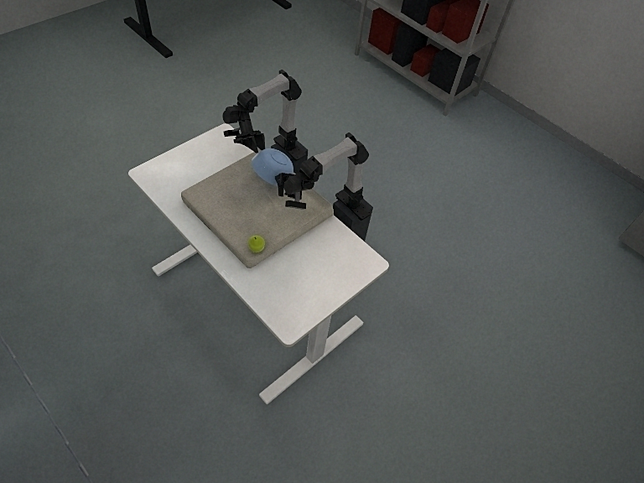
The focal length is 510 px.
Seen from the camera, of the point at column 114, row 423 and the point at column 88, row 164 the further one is the point at column 88, row 164.
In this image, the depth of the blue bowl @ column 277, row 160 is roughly 2.28m.
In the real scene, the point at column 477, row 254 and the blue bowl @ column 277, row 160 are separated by 1.62m, point to point.
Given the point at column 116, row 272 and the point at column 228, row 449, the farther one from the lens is the point at column 116, row 272.
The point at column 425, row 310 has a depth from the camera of 3.01m.
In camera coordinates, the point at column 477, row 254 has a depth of 3.29m.
